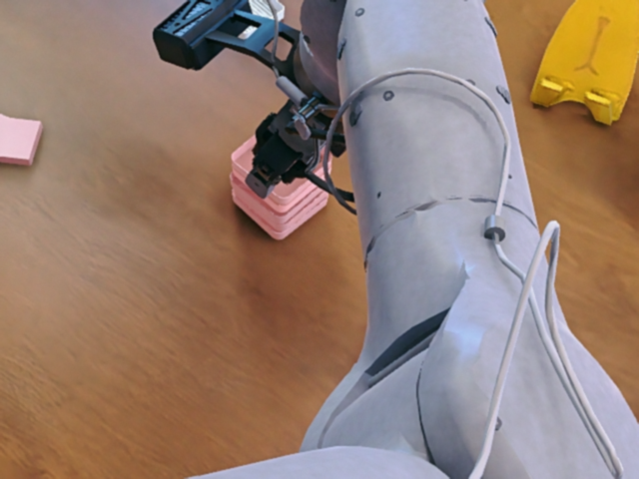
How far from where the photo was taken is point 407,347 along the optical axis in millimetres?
439

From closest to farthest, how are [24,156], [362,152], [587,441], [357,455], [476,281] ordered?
[357,455], [587,441], [476,281], [362,152], [24,156]

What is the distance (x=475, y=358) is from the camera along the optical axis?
0.360 metres

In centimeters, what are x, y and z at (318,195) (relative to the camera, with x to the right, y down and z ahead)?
(-0.1, -3.7, 87.5)

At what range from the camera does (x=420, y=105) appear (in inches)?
19.23

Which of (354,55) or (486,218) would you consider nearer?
(486,218)

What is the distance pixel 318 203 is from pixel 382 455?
54.5 centimetres

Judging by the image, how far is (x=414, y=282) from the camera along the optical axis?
441 mm

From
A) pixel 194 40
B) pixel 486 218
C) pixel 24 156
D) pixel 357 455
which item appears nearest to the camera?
pixel 357 455

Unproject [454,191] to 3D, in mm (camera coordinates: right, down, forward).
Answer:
(59, -21, 462)

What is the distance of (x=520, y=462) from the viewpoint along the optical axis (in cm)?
34.0

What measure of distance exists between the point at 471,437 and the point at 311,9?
1.045 feet

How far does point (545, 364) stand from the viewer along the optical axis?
0.377 metres

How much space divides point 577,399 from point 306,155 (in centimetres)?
41.3

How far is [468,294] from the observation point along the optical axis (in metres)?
0.404

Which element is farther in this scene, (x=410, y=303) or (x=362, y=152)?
(x=362, y=152)

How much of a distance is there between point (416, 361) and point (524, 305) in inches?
3.11

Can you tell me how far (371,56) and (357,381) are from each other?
0.162m

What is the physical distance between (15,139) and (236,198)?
197mm

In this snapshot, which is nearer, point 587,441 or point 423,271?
point 587,441

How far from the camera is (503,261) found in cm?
42.5

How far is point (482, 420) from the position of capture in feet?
1.133

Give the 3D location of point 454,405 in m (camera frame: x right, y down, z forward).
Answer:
(0.045, 0.055, 0.351)
